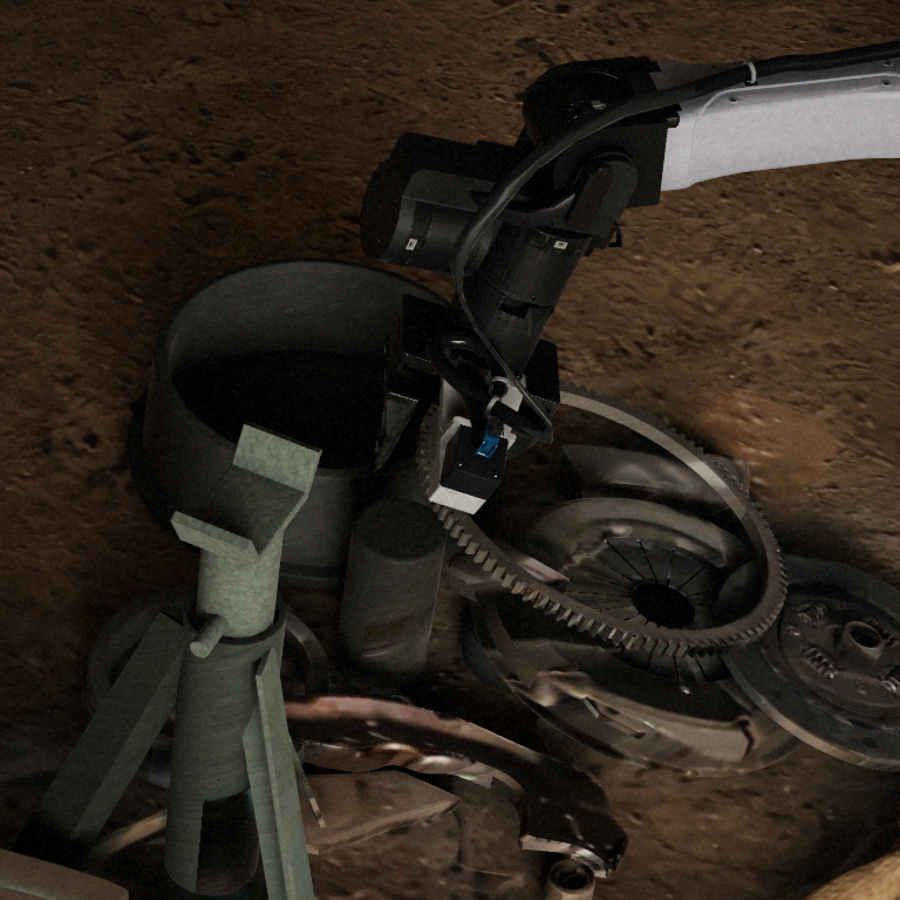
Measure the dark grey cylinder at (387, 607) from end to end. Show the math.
True size ≈ 12.5 cm
Opposite edges: (375, 693), (404, 499)
Size in pixels = sqrt((404 - 375)^2 + (693 - 499)^2) = 196 px
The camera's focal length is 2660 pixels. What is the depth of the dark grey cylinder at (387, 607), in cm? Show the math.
Distance = focal length * true size / size in pixels = 2660 * 12.5 / 196 = 169.6 cm
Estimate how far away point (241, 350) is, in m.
1.827
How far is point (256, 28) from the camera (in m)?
2.159
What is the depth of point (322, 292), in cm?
181.1
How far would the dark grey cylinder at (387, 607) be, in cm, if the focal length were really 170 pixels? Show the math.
Distance = focal length * true size / size in pixels = 170 * 12.5 / 196 = 10.8 cm
